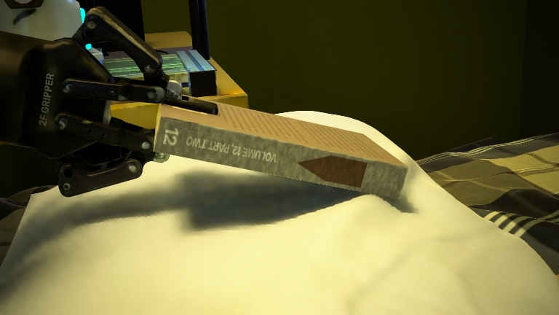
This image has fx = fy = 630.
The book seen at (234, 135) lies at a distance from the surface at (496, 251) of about 19 centimetres.
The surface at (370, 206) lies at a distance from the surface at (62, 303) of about 20 centimetres.
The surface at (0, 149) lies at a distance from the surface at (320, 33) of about 119 centimetres.
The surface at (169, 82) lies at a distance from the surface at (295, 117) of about 27 centimetres.
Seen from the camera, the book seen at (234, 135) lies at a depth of 40 centimetres.
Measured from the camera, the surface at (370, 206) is 42 centimetres away.
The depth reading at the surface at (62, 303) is 36 centimetres.
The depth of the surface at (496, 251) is 41 centimetres.
